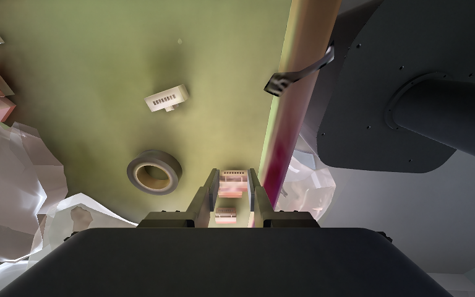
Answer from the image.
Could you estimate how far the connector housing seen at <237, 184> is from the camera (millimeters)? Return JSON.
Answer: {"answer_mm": 165}
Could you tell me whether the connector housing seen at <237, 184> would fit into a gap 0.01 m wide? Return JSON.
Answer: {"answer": false}
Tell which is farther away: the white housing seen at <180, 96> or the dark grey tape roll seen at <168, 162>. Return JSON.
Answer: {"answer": "dark grey tape roll"}
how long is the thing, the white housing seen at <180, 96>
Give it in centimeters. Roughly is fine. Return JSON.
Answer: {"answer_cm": 4}
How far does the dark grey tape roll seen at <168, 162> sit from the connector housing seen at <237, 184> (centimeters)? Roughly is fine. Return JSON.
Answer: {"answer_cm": 8}
